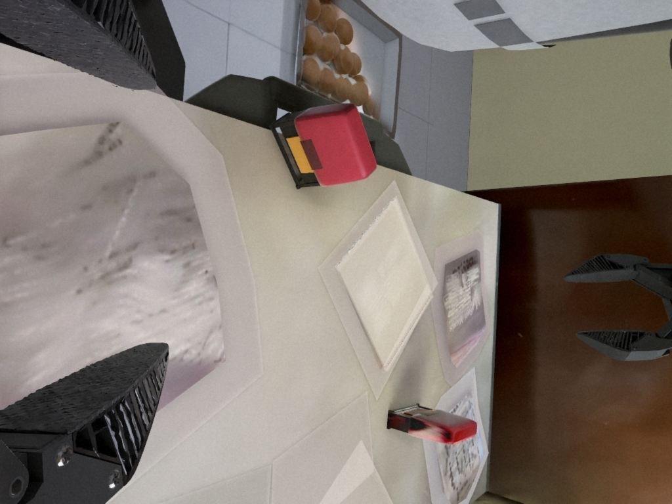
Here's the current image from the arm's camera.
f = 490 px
[INFO] closer to camera (the red self-inking stamp at (328, 129) vs the flat rectangular sheet at (386, 278)): the red self-inking stamp
[INFO] the brown oval food at (327, 14) vs the spot at pixel (313, 96) farther: the brown oval food at (327, 14)
[INFO] camera-nearest of the spot at pixel (488, 418) and the spot at pixel (129, 297): the spot at pixel (129, 297)
